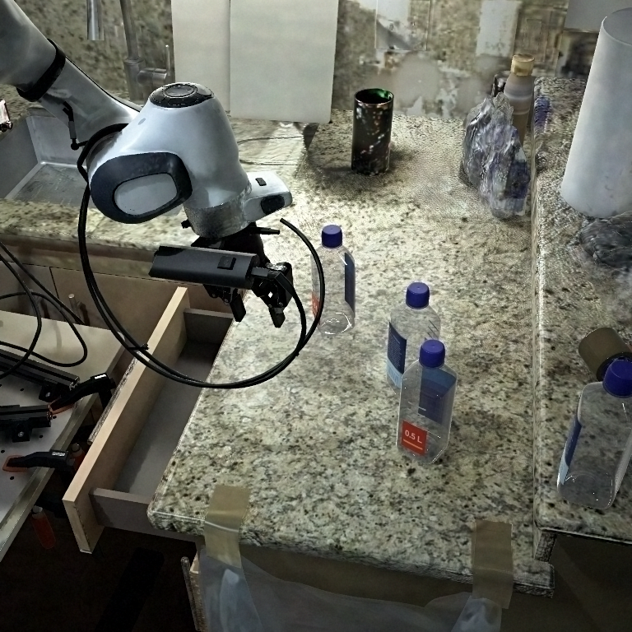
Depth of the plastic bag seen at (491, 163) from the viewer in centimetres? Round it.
146
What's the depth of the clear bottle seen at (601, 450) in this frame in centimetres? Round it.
79
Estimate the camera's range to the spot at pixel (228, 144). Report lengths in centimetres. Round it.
90
